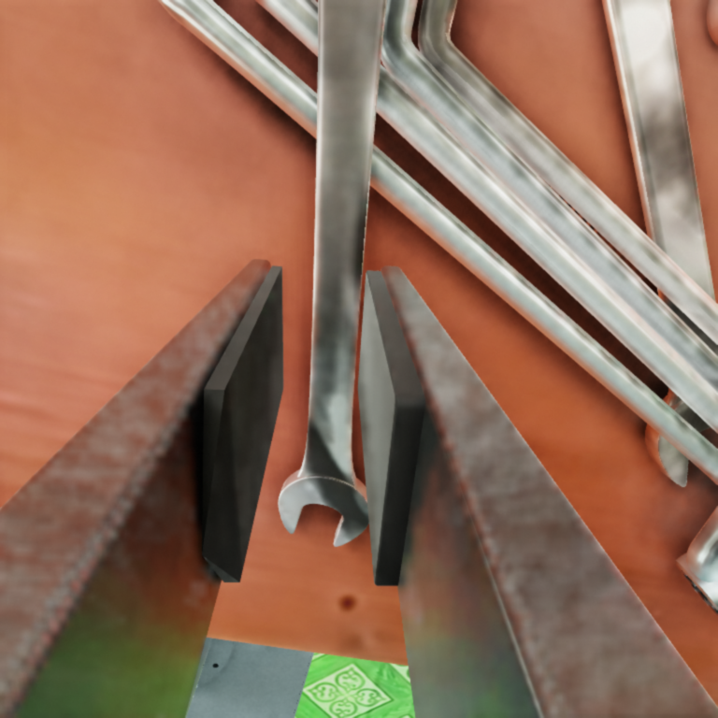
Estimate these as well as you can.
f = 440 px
fingertips → the spot at pixel column 37, row 321 (millimeters) = 74
forward end effector travel left to the spot at pixel column 167, row 74 (millimeters) = 26
hand-frame displacement to the spot at pixel column 277, row 478 (millimeters; use signs: + is right and down and forward) = [-16, 50, 11]
